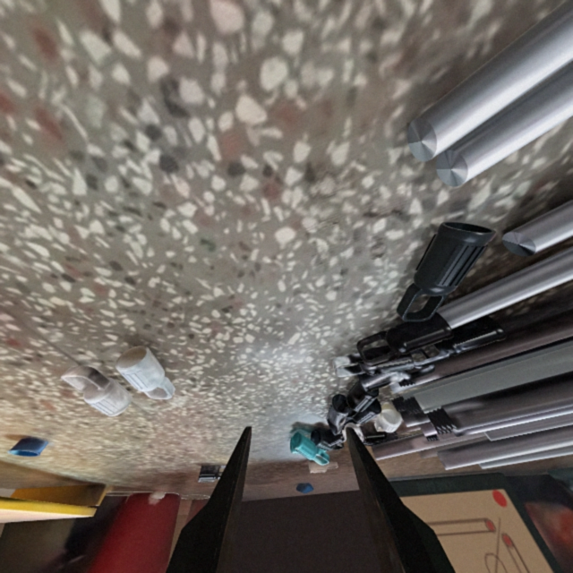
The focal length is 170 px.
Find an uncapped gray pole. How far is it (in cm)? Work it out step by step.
Position in the image: (457, 112)
Edge pixels: (483, 65), (512, 102)
Size in the image = √((512 - 483)² + (102 - 65)²) = 47 px
Physical size ≈ 2.1 cm
Depth = focal length × physical size / size in the image = 170 × 2.1 / 47 = 7.6 cm
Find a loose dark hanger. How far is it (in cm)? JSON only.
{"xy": [338, 416], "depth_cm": 25.3}
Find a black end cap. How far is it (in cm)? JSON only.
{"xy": [445, 263], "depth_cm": 11.4}
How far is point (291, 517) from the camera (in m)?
0.951
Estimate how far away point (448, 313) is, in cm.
15.6
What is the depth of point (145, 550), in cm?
62.8
